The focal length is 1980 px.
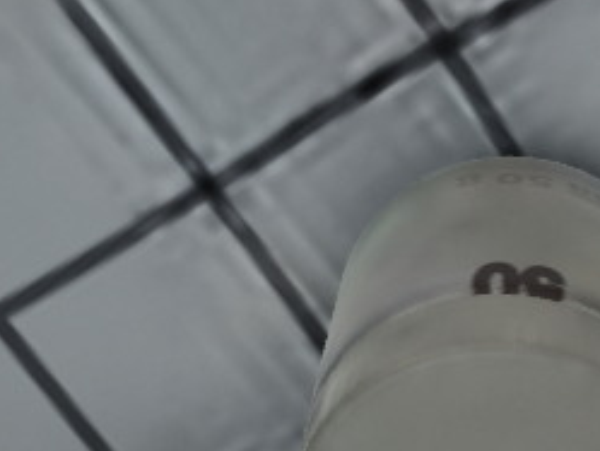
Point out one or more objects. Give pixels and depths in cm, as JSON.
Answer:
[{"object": "whitish jar", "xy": [512, 220], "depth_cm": 24.1}]

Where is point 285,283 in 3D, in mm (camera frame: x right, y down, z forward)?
(-2, 8, 275)

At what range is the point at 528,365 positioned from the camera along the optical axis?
212 millimetres

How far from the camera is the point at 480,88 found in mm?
260

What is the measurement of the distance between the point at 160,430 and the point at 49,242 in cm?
3.2

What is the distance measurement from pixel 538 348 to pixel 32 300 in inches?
3.67

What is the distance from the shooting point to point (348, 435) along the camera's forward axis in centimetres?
21.8

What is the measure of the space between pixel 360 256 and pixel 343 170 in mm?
16

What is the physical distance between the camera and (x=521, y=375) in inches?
8.37

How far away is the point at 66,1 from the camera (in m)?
0.262

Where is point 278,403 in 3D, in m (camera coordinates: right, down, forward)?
(-0.003, 0.025, 0.283)

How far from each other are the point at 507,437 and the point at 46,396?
0.092m

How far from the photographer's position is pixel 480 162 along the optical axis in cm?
25.9

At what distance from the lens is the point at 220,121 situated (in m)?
0.266

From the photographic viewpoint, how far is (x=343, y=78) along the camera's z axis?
262 mm
